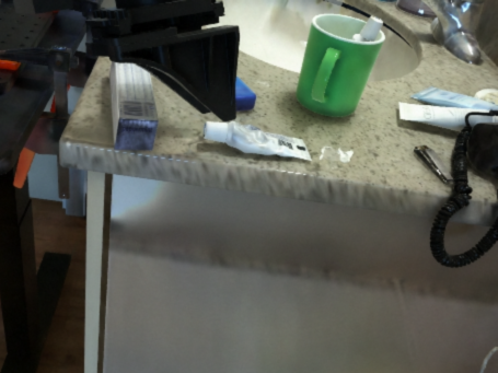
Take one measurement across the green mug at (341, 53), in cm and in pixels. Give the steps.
Physical size ≈ 11.1 cm
Edges: (326, 115), (351, 17)
Apparent size = √((351 - 326)² + (115 - 17)²) = 101 px
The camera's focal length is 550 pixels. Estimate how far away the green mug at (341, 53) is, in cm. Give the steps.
Distance from the camera = focal length · physical size / apparent size = 550 · 11.1 / 101 = 60.4 cm
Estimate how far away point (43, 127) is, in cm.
72.9
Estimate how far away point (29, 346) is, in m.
1.176
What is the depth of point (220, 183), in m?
0.497
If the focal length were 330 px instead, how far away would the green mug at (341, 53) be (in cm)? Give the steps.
Distance from the camera = focal length · physical size / apparent size = 330 · 11.1 / 101 = 36.3 cm
